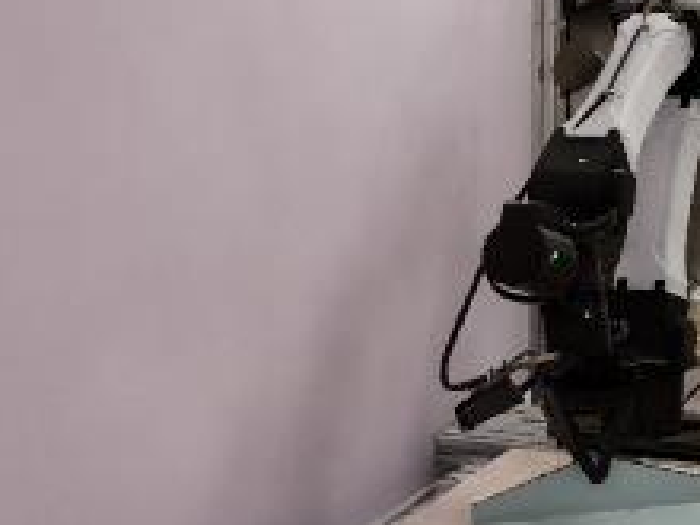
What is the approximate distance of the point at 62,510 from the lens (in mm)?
869

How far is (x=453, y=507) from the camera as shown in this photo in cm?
113.2

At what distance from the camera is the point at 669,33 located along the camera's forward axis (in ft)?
3.94

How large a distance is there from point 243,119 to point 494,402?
298 mm

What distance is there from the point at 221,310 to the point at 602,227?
0.32 metres

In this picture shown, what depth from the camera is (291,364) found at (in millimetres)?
1110

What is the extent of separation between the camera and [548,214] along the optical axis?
1.04 metres

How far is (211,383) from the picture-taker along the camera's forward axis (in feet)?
3.31

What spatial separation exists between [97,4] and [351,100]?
0.34 meters

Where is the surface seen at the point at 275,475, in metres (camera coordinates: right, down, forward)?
(-0.061, 0.176, 1.097)

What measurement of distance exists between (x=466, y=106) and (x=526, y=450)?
36.8cm

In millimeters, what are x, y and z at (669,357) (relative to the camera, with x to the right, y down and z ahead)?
(305, 91, 1237)

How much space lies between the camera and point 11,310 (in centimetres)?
81.9

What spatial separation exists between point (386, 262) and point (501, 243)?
8.85 inches

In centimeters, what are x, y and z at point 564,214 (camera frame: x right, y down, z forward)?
(17.5, -3.9, 106.5)

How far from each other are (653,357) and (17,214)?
2.144 ft

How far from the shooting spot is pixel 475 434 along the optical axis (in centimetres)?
136.7

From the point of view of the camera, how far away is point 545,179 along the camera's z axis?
1.11 m
